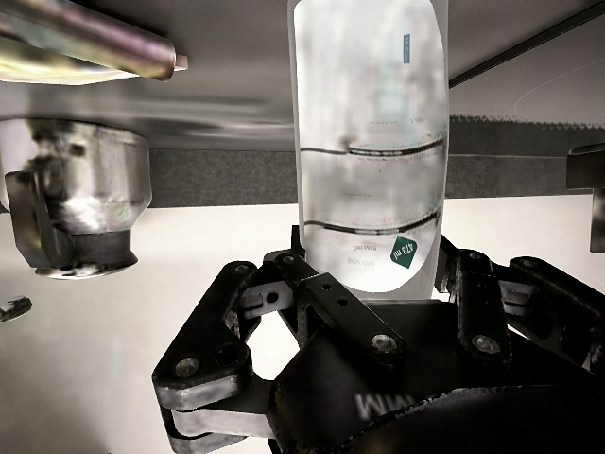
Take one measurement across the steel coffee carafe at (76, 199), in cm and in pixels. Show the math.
Actual size ≈ 18.3 cm
Edge pixels: (76, 120), (76, 279)
Size in the image = 279 − 120 = 159 px
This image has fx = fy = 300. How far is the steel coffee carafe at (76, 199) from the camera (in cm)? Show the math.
Depth = focal length × actual size / size in the image = 300 × 18.3 / 159 = 34.5 cm
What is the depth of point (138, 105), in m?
0.29
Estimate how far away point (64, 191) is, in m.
0.32
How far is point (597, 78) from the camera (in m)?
0.25
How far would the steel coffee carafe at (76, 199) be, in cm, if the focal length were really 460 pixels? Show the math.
Depth = focal length × actual size / size in the image = 460 × 18.3 / 159 = 52.9 cm
